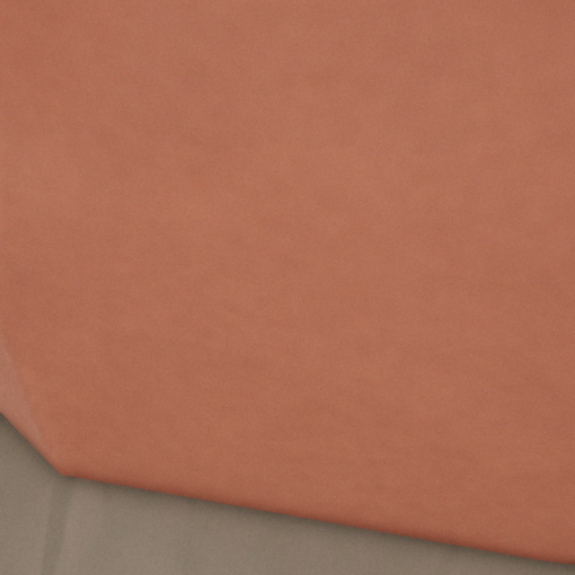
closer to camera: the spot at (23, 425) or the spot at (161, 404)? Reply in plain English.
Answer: The spot at (161, 404) is nearer.
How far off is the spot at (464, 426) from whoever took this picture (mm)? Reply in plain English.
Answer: The depth is 445 mm.
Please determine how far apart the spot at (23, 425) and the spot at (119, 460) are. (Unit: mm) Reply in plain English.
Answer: My estimate is 67 mm.
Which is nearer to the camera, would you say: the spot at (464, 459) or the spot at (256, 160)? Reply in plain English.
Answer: Should be the spot at (256, 160).
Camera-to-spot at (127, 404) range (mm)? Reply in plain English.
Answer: Approximately 498 mm.
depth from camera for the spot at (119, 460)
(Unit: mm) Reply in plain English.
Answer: Estimated at 539 mm.
